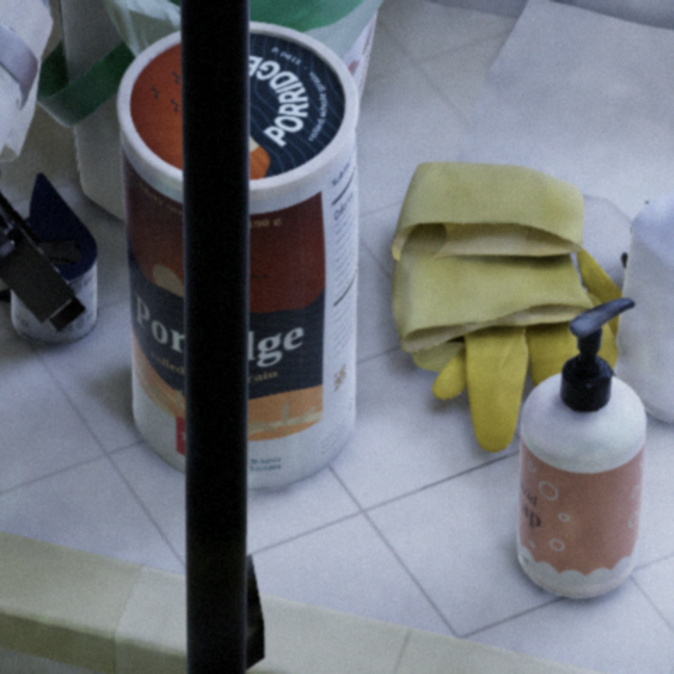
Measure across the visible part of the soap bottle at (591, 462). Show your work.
Physical size ≈ 6.7 cm
Edges: (519, 460), (644, 464)
Apparent size = √((644 − 519)² + (464 − 460)²) = 125 px
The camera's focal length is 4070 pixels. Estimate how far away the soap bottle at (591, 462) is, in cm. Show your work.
Distance = focal length × physical size / apparent size = 4070 × 6.7 / 125 = 218.2 cm
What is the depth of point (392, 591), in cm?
224.7
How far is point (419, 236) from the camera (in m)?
2.401
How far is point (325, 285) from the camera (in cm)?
221.0
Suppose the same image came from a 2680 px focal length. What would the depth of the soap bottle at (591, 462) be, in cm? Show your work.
Distance = focal length × physical size / apparent size = 2680 × 6.7 / 125 = 143.6 cm
